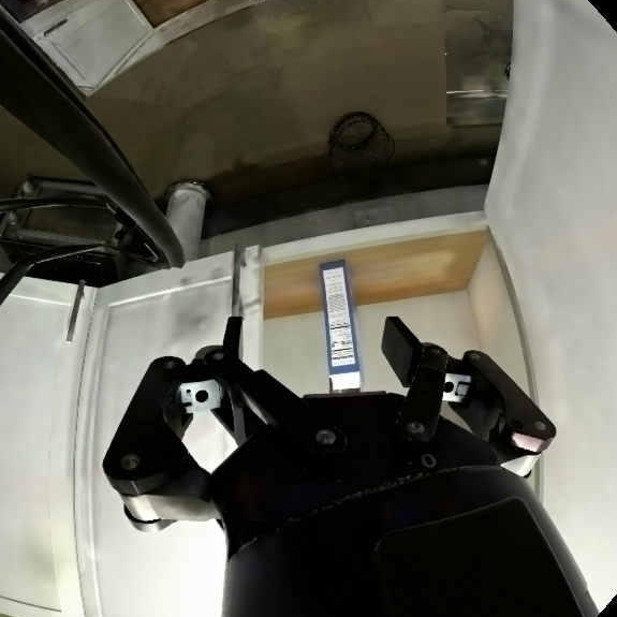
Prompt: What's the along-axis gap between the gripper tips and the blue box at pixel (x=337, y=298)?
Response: The blue box: 35.7 centimetres.

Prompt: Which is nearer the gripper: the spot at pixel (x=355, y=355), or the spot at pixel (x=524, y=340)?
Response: The closer one is the spot at pixel (x=355, y=355).

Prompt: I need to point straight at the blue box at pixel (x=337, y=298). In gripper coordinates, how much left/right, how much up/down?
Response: The in-plane displacement from the gripper axis to the blue box at pixel (x=337, y=298) amounts to 10.9 centimetres to the right and 12.4 centimetres down.

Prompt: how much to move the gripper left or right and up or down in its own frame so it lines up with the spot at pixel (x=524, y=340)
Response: The sideways and vertical offset from the gripper's axis to the spot at pixel (x=524, y=340) is 37.3 centimetres to the right and 10.8 centimetres down.

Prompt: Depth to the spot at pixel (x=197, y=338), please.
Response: Estimated at 55.5 centimetres.

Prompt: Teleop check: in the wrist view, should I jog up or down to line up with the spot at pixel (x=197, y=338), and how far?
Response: Move 19.2 centimetres down.

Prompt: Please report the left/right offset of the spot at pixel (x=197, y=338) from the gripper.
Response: 14.5 centimetres to the left to line up with the spot at pixel (x=197, y=338).

